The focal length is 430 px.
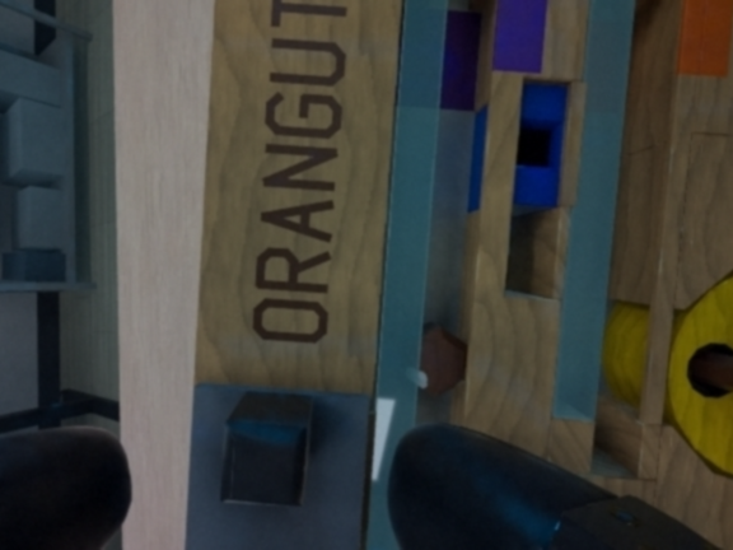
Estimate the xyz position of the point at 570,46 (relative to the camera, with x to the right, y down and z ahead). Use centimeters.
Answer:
(4.2, -4.8, 9.3)

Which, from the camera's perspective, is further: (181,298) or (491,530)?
(181,298)

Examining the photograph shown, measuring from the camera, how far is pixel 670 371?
98 millimetres

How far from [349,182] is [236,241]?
2.7cm

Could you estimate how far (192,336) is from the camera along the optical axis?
0.383 m

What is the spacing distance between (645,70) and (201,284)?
118 mm

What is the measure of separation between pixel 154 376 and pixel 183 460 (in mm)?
88

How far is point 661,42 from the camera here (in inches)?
4.20

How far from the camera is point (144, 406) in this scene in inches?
16.90

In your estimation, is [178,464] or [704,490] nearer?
[704,490]

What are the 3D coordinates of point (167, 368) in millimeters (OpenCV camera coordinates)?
(-195, 91, 406)

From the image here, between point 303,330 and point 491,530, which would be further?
point 303,330

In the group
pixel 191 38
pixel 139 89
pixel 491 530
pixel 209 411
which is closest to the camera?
pixel 491 530

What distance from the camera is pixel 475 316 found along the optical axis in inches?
3.70

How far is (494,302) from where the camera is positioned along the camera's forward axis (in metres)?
0.094

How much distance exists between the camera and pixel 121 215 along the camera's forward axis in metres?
0.460

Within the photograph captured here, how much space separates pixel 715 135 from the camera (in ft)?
0.314

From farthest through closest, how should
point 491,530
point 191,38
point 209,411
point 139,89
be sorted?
1. point 139,89
2. point 191,38
3. point 209,411
4. point 491,530

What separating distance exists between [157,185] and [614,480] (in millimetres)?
438

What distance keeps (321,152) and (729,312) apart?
0.094 metres

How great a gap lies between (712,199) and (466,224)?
51 mm

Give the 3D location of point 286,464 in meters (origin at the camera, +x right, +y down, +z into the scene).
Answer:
(-0.013, 0.031, 0.070)

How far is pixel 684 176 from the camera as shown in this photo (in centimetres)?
9.6
